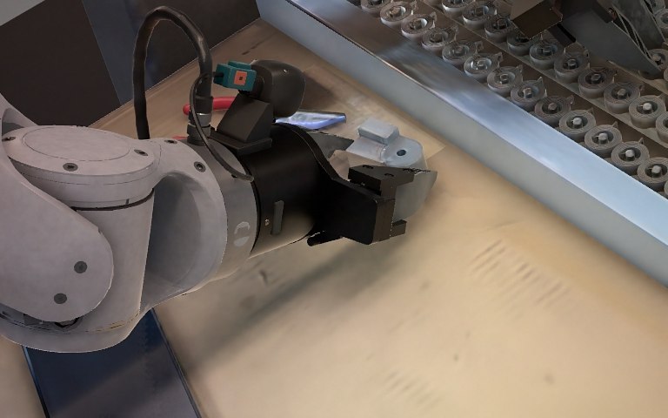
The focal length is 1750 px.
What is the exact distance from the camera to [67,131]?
852 millimetres

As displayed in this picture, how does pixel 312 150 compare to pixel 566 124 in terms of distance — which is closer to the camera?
pixel 312 150

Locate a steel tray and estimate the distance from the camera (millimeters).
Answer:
(494,138), 1011 millimeters

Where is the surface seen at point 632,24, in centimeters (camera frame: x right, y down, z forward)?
(17.9, -11.0, 104.6)

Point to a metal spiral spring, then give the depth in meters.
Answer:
(590, 77), 1.045 meters

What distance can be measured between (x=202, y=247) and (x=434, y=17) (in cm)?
31.6

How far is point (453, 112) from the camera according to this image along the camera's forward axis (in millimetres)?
1038

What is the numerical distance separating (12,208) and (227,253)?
13.8 centimetres

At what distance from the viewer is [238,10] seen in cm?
126.2

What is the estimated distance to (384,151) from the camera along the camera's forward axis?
103.9 cm

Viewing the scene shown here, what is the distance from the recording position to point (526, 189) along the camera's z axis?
1013 millimetres

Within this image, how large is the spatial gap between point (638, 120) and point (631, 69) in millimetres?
56

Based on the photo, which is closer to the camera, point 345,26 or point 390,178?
point 390,178

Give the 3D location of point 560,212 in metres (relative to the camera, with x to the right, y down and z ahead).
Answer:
(0.129, 0.002, 0.994)

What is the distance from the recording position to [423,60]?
1073mm

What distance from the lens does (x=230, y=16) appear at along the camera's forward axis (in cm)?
126.0

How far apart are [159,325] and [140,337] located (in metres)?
0.013

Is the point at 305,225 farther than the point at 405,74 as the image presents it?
No

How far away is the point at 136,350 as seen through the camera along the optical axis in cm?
97.4
